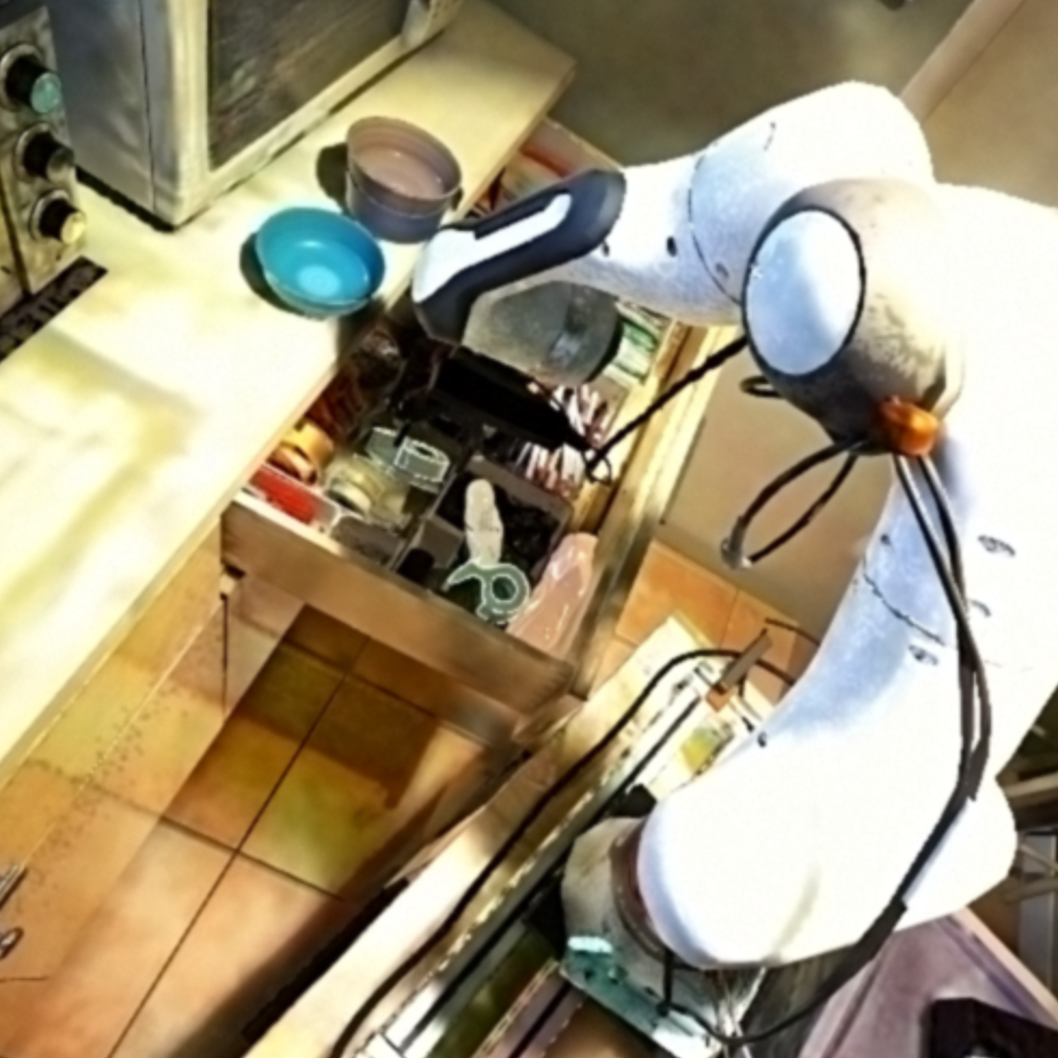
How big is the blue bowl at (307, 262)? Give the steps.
Physical size ≈ 12.0 cm
Opposite edges: (274, 213), (364, 304)
Size in the image = √((364 − 274)² + (304 − 213)²) = 128 px
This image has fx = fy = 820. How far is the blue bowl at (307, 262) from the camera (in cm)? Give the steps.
Distance = focal length × physical size / size in the image = 820 × 12.0 / 128 = 76.9 cm
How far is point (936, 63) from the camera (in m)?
1.002
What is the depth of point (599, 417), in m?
1.113
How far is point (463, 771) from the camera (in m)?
1.589
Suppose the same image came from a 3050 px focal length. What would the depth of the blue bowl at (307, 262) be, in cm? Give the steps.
Distance = focal length × physical size / size in the image = 3050 × 12.0 / 128 = 285.9 cm
